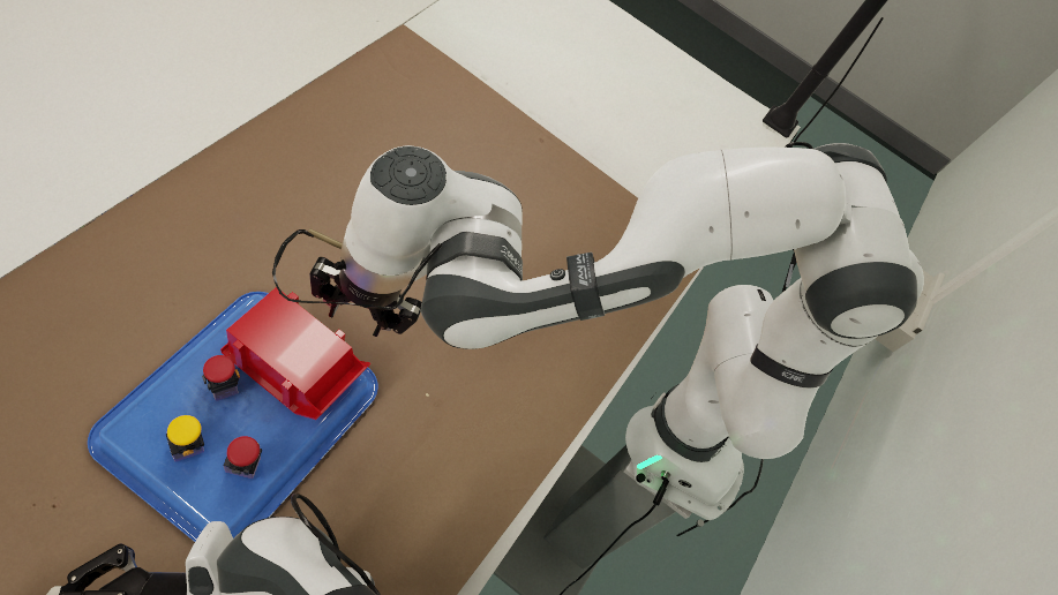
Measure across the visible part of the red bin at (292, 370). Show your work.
Real size ~ 17.3 cm
Edge pixels: (245, 312), (342, 392)
Size in pixels = sqrt((342 - 245)**2 + (392 - 312)**2) = 126 px
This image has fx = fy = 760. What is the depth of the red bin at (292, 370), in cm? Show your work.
Distance from the camera = focal length * real size / size in pixels = 760 * 17.3 / 126 = 104.3 cm
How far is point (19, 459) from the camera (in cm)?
99.4
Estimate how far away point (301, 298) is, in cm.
120.9
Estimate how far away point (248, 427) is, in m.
1.05
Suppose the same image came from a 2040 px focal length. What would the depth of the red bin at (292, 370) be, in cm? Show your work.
Distance from the camera = focal length * real size / size in pixels = 2040 * 17.3 / 126 = 280.1 cm
